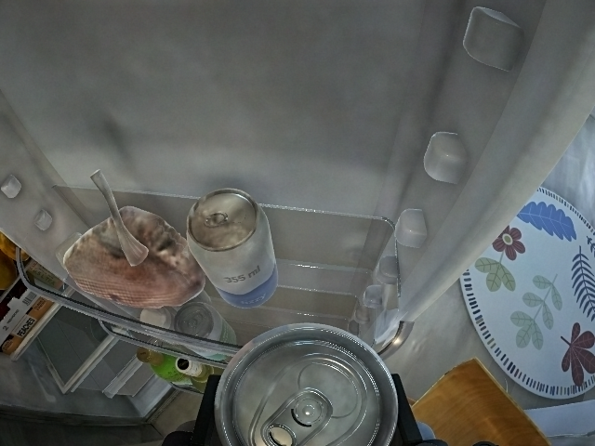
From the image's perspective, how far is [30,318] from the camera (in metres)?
0.562

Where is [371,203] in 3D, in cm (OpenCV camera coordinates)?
(6.0, -1.6, 24.4)

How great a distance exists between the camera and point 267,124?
0.632 ft

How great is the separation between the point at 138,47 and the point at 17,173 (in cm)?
22.1

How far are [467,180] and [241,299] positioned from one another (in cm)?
21.8

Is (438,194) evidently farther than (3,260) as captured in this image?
No

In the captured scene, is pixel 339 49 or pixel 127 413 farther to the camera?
pixel 127 413

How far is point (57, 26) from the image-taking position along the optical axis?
0.129 meters

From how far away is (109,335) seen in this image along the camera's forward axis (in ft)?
2.440

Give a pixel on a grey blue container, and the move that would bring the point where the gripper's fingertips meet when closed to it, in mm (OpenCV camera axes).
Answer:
(236, 235), offset (-46, -61, 88)

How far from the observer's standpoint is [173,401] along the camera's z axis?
114.2 cm

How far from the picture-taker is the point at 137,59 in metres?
0.156

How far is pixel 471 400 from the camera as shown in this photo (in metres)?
0.622

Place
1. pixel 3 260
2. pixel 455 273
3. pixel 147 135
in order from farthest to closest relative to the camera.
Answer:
pixel 3 260, pixel 147 135, pixel 455 273

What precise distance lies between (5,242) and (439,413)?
41.43 inches

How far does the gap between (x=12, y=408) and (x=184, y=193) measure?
73.0cm

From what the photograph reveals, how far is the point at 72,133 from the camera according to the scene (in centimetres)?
21.7

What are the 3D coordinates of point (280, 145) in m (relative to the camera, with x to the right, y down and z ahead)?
(-0.012, -0.053, 0.207)
